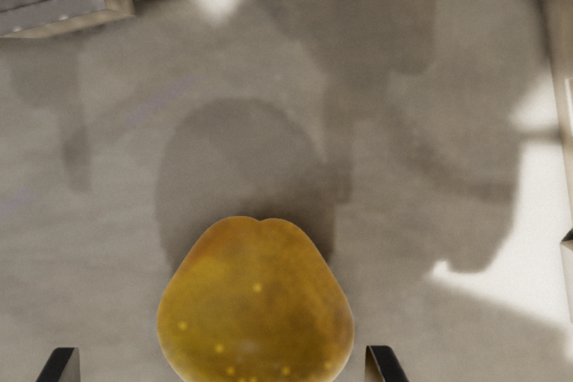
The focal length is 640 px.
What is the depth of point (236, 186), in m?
0.222
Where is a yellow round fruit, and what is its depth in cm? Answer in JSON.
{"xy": [260, 355], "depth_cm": 17.4}
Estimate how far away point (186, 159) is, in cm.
22.0
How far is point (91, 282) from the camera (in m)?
0.230
